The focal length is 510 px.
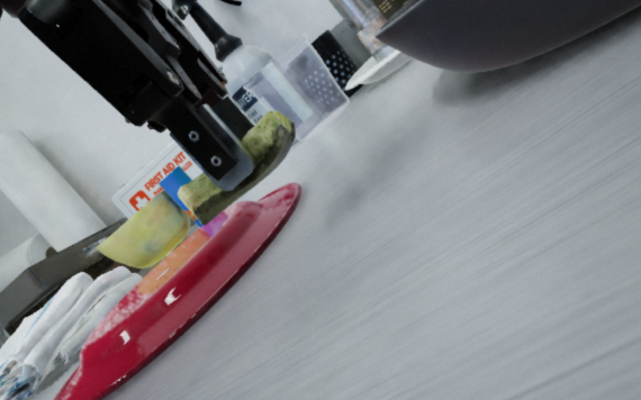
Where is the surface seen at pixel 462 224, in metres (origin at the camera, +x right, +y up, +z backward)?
(0.045, -0.008, -0.164)

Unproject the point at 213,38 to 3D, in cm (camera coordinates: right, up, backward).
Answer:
(-16.3, 24.5, -77.6)

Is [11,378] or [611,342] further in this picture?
[11,378]

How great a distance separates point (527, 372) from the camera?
0.095m

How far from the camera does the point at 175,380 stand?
0.800 ft

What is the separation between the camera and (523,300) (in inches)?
4.44

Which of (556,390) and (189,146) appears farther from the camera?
(189,146)

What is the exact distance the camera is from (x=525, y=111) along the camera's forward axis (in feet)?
0.672

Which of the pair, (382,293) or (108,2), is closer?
(382,293)

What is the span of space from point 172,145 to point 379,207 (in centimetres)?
67.6

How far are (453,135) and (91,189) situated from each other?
0.951m

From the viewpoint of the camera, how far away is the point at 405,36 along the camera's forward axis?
0.830 ft

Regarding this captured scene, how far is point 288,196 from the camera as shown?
16.30 inches

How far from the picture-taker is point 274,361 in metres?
0.181

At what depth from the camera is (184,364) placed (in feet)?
0.834

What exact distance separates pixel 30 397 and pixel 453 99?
552 mm

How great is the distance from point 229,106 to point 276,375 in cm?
16.0
